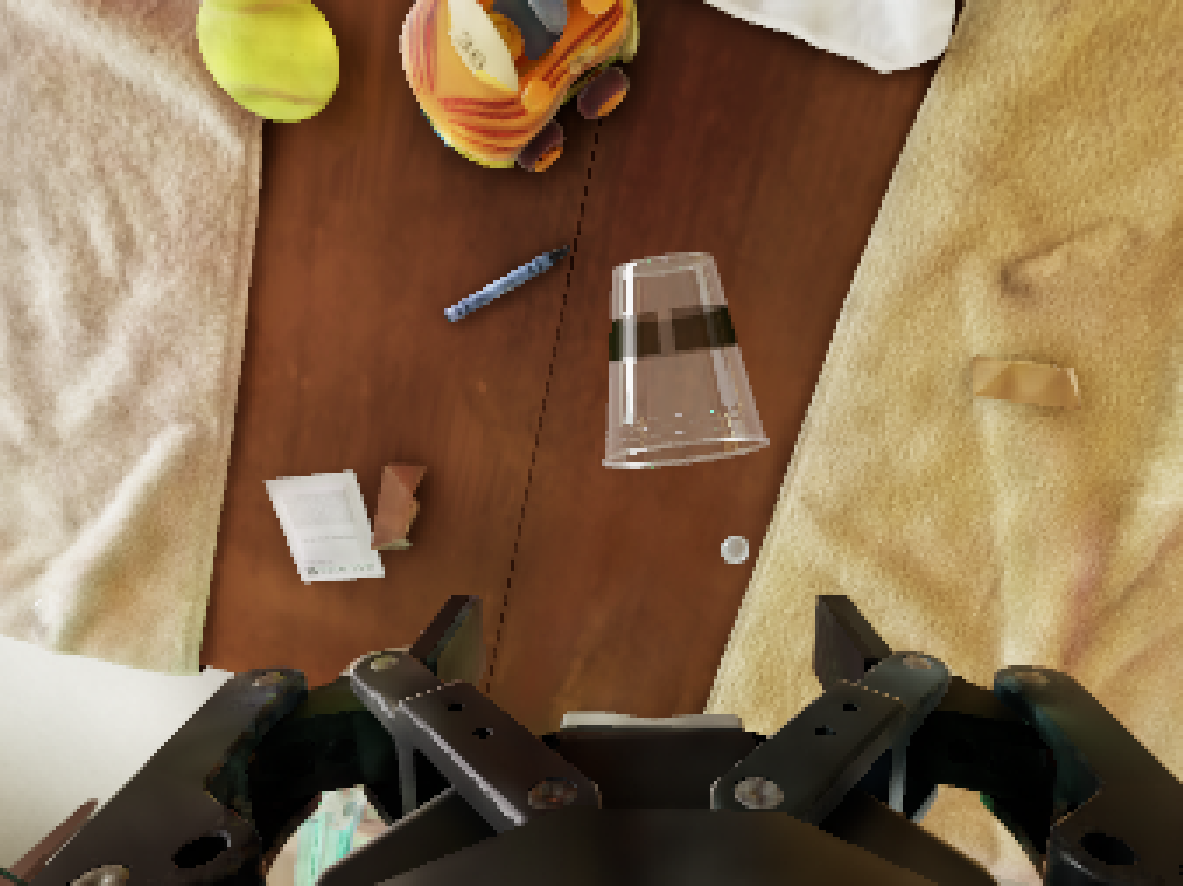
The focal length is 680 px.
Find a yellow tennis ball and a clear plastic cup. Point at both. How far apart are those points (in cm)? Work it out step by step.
Yellow tennis ball: at (264, 22), depth ~ 32.6 cm
Clear plastic cup: at (666, 390), depth ~ 35.5 cm
Gap across the image ~ 25.8 cm
Depth gap = 35.5 - 32.6 = 2.9 cm
Distance = sqrt(gap across the image**2 + depth gap**2) = sqrt(25.8**2 + 2.9**2) = 26.0 cm
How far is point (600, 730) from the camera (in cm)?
11.1
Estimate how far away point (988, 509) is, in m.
0.442
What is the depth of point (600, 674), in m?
0.512
